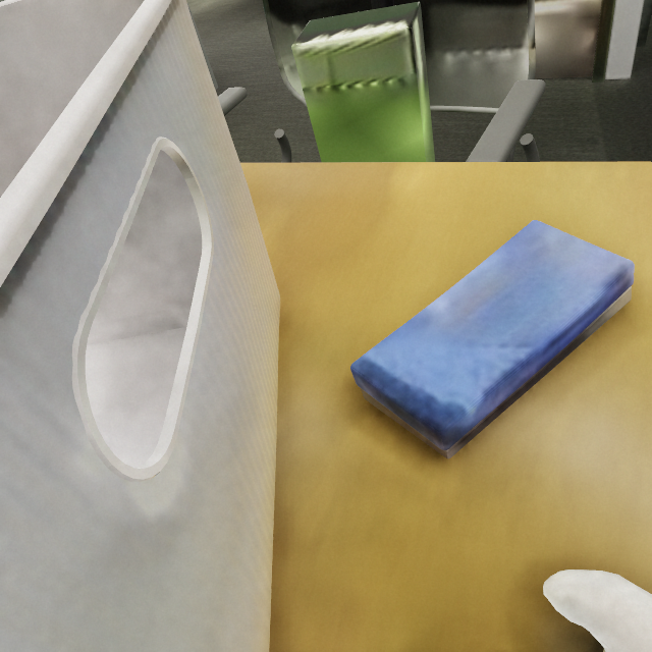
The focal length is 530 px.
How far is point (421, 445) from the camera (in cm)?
21.2
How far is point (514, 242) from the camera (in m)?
0.245
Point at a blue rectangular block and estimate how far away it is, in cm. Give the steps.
Position in the image: (499, 359)
Edge pixels: (457, 283), (541, 378)
Size in pixels = sqrt((541 - 457)^2 + (378 - 283)^2) = 127 px
Physical size: about 5.4 cm
Depth = focal length * physical size / size in pixels = 530 * 5.4 / 127 = 22.5 cm
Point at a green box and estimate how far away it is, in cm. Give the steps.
Position in the image: (357, 118)
Edge pixels: (303, 93), (427, 81)
Size in pixels = sqrt((427 - 303)^2 + (93 - 81)^2) = 125 px
Physical size: about 18.5 cm
Depth = focal length * physical size / size in pixels = 530 * 18.5 / 125 = 78.4 cm
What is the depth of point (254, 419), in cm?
17.5
